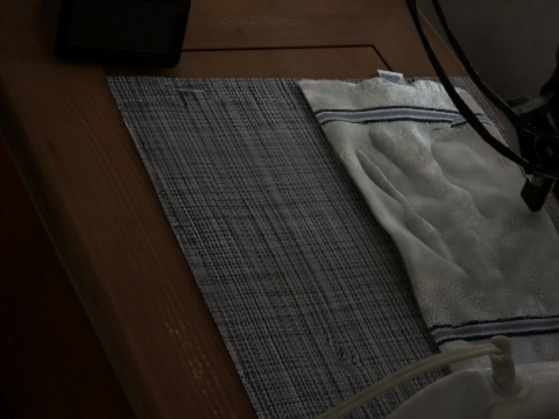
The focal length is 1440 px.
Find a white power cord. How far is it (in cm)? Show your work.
Position in the image: (431, 363)
Opposite edges: (330, 408), (493, 344)
Size in the image = sqrt((493 - 330)^2 + (408 - 344)^2) = 175 px
Real size ≈ 9.2 cm
Depth = focal length * real size / size in the image = 1440 * 9.2 / 175 = 75.7 cm
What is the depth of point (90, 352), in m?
1.02
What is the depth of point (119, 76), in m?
1.08
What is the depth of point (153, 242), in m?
0.96
